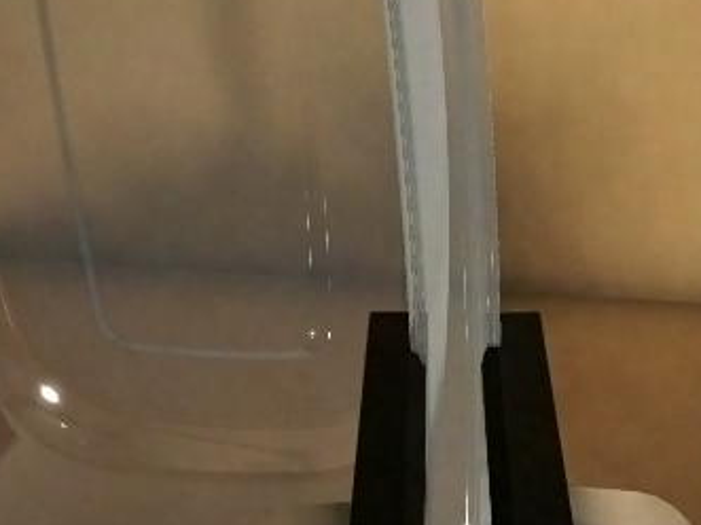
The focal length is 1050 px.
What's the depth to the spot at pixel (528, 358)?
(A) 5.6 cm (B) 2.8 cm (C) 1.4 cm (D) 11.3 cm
(D) 11.3 cm
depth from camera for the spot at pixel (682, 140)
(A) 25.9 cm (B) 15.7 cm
(A) 25.9 cm
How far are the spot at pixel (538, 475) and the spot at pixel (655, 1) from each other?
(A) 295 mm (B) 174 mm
(B) 174 mm
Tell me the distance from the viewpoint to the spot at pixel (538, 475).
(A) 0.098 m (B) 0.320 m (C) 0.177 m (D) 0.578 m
(A) 0.098 m
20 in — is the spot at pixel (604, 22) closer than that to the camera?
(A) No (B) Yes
(B) Yes
